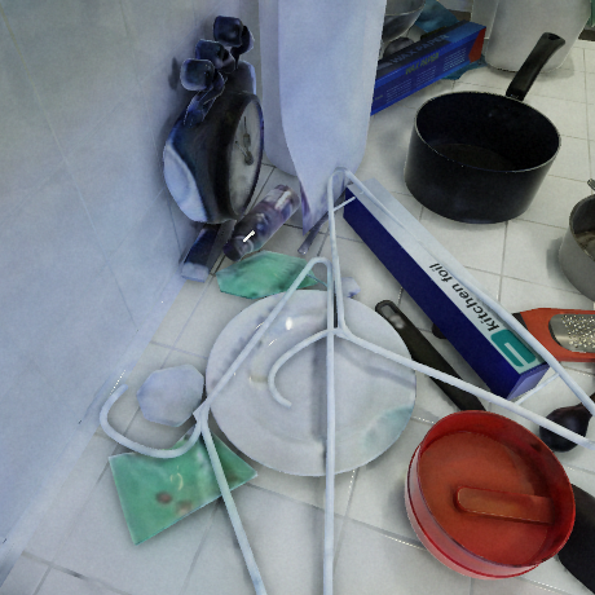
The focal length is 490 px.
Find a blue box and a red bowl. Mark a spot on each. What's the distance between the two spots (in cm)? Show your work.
Blue box: pixel (402, 78), depth ≈ 80.3 cm
Red bowl: pixel (489, 490), depth ≈ 40.8 cm
Offset across the image ≈ 52.7 cm
Depth offset = 80.3 - 40.8 = 39.5 cm
Distance = sqrt(offset across the image^2 + depth offset^2) = sqrt(52.7^2 + 39.5^2) = 65.9 cm
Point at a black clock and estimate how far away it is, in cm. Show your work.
Pixel: (206, 158)
Edge pixels: (186, 279), (241, 20)
Apparent size = sqrt((241 - 186)^2 + (279 - 20)^2) = 265 px
Real size ≈ 28.0 cm
Depth = focal length * real size / apparent size = 490 * 28.0 / 265 = 51.8 cm
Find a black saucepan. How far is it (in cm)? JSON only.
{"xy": [468, 146], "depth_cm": 76.0}
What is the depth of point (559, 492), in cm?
39.5
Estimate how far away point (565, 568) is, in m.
0.41
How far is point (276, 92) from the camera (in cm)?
63.1
